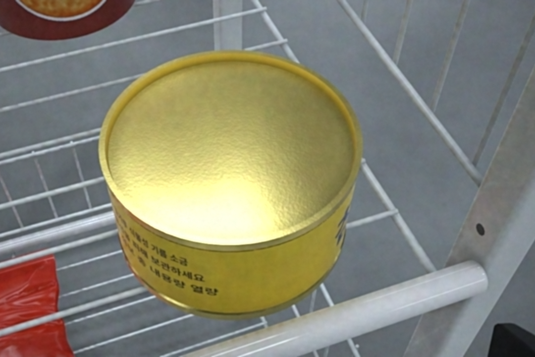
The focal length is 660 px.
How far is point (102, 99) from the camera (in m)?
0.716
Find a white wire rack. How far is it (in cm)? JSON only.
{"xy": [502, 221], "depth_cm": 18.0}
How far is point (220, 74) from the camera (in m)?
0.208
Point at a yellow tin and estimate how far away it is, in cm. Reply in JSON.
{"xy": [195, 196], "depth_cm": 17.7}
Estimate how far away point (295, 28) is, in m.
0.788
